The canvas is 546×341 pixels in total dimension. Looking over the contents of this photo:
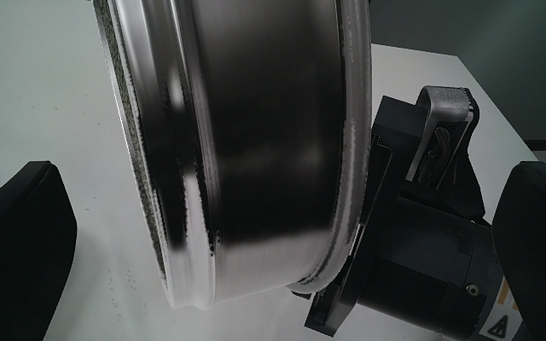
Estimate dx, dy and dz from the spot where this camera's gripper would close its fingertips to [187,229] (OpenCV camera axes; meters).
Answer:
(-0.023, 0.008, 0.005)

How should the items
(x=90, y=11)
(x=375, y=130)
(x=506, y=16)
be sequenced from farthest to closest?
(x=506, y=16)
(x=90, y=11)
(x=375, y=130)

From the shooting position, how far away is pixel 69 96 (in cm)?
45.5

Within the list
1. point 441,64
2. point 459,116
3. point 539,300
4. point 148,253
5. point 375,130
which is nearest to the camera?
point 539,300

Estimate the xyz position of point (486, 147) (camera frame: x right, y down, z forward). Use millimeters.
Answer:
(299, -32, 718)

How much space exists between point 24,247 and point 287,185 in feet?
0.183

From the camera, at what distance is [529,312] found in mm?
103

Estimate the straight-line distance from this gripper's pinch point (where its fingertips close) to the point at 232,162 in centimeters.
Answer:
1.4

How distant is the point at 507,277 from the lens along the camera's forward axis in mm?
111

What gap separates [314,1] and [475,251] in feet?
0.539

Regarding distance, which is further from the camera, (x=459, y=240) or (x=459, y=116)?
(x=459, y=116)

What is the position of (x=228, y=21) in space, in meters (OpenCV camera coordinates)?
(-0.009, -0.029, 0.099)

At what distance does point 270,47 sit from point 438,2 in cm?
149.6

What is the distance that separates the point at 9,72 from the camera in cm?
44.3

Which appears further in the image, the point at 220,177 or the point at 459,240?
the point at 459,240

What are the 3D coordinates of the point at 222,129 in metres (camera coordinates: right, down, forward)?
(-0.010, -0.009, 0.105)

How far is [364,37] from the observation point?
0.338 feet

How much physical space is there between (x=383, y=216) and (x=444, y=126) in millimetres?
87

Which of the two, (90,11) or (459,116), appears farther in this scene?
(90,11)

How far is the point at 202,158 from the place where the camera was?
0.106 metres

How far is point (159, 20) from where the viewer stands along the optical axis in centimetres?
9.5

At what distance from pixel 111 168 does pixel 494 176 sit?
0.496 m

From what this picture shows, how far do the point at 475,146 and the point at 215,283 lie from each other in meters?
0.647

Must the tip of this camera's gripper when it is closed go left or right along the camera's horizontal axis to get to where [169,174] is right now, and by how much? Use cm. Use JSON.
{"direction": "left", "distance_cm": 2.5}

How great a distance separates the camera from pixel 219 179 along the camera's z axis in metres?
0.111

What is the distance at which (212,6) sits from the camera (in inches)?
3.82

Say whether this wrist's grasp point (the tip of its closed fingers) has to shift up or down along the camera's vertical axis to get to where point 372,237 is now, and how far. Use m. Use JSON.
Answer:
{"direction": "down", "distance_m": 0.023}
